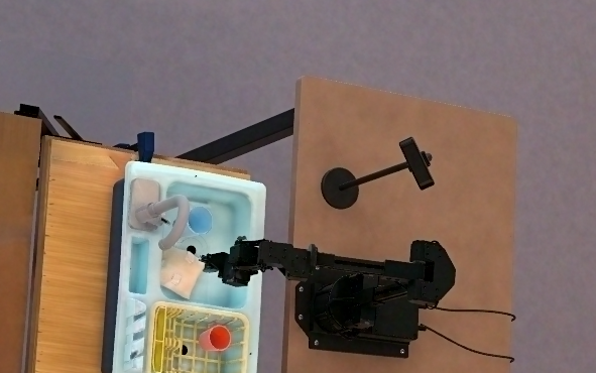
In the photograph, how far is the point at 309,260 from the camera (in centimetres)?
434.7

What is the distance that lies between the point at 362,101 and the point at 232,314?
556mm

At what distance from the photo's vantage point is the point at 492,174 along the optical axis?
16.323 feet

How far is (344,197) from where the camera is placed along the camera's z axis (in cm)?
479.2

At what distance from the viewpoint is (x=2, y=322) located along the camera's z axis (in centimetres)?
431.6

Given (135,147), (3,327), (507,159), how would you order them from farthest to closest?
(507,159)
(135,147)
(3,327)

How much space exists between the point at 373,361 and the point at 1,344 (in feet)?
2.534

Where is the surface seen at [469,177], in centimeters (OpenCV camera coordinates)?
(31.8, -1.6, 494.8)

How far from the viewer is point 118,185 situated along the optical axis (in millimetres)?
4516

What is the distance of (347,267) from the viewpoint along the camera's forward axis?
4.361m

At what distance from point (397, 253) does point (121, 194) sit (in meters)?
0.598

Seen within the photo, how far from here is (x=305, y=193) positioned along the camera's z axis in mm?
4764

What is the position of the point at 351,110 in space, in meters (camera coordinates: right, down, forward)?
(0.097, -0.138, 4.845)

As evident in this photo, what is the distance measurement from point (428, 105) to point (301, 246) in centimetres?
39.7

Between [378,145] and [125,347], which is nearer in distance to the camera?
[125,347]

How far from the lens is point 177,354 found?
452.1 centimetres

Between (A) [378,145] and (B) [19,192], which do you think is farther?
(A) [378,145]
